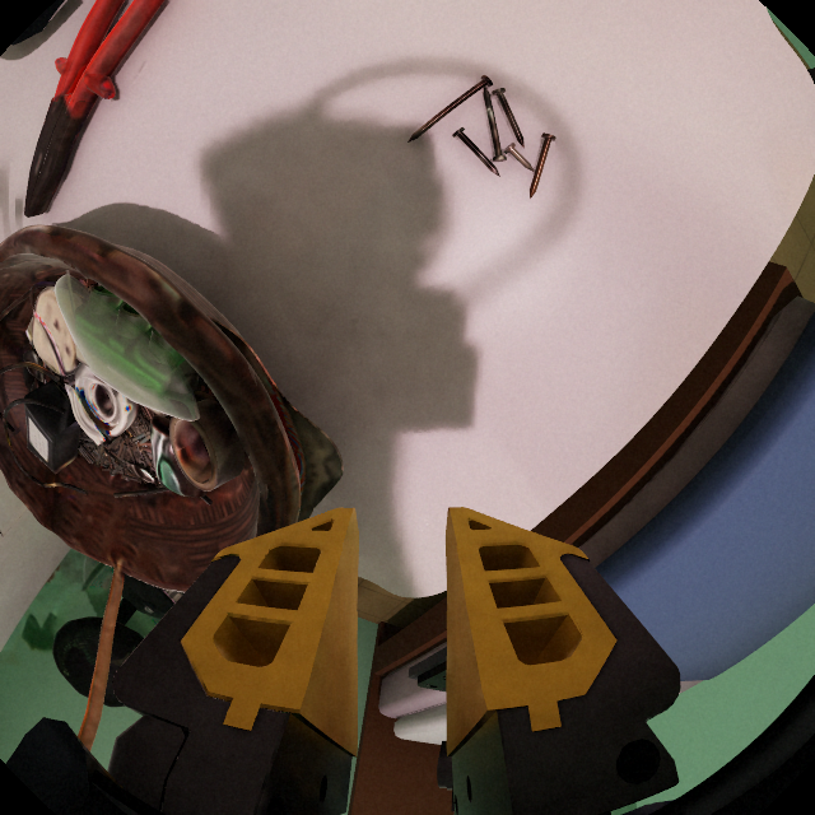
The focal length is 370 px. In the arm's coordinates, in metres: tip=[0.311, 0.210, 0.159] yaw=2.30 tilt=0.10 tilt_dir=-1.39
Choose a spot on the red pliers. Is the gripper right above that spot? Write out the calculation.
Red pliers: pixel (41, 203)
Going straight down, the gripper lands at: (420, 375)
Offset right in the picture ≈ -0.232 m
Offset up in the picture ≈ 0.122 m
Picture right, in the arm's axes = (cos(yaw), sin(yaw)) = (cos(2.30), sin(2.30)) = (-0.666, 0.746)
Picture up, in the arm's axes = (-sin(yaw), cos(yaw)) = (-0.746, -0.666)
Move = offset right * picture right + offset up * picture up = -0.232 * (-0.666, 0.746) + 0.122 * (-0.746, -0.666) = (0.064, -0.254) m
Goal = tip + move = (0.311, 0.210) + (0.064, -0.254) = (0.375, -0.044) m
Length of the move = sqrt(0.064^2 + (-0.254)^2) = 0.262 m
Lined up (within 0.02 m)? 0.262 >= 0.02, so no
